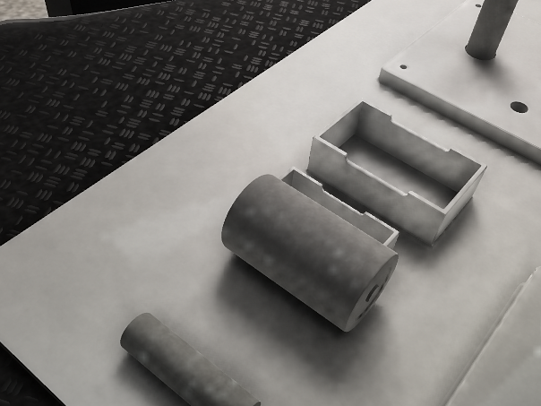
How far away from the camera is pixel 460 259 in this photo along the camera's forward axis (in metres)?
0.24

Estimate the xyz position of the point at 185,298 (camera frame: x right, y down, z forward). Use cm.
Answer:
(-3.2, 3.6, 21.6)

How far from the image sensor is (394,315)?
21.7cm

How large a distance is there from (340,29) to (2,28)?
0.636ft

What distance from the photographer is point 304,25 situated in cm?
36.5

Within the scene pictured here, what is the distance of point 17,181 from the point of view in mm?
258

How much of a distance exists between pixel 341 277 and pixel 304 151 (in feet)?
0.32

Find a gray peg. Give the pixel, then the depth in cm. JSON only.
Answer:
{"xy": [485, 34], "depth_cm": 31.5}

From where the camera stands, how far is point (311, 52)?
1.088 ft

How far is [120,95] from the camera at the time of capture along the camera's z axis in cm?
30.5

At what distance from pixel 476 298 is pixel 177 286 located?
0.12m

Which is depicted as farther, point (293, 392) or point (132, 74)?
point (132, 74)

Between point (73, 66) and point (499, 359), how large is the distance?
10.09 inches

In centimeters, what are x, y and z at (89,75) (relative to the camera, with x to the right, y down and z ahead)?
(-9.7, -6.8, 31.4)

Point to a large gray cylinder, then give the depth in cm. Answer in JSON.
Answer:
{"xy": [330, 249], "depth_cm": 19.5}

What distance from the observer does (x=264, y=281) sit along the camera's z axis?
0.733 feet

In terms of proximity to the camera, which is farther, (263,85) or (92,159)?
(263,85)

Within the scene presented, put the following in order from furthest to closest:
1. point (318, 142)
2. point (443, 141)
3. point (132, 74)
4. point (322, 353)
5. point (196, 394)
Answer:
point (132, 74)
point (443, 141)
point (318, 142)
point (322, 353)
point (196, 394)

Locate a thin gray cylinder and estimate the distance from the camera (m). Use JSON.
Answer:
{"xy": [184, 381], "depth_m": 0.179}

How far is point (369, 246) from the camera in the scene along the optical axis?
196mm
